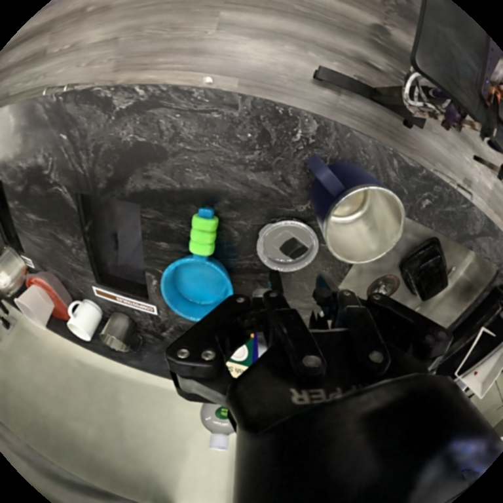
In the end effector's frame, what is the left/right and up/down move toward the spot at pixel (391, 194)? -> right: 9.4 cm, up: 7.3 cm
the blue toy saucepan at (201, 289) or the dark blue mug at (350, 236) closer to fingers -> the dark blue mug
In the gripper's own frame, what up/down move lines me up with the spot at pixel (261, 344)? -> down: 29.7 cm
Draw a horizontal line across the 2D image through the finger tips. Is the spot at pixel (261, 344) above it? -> no
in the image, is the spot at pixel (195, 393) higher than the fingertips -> no
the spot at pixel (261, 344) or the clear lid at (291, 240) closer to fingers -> the clear lid at (291, 240)
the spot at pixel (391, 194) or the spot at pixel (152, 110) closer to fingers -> the spot at pixel (391, 194)
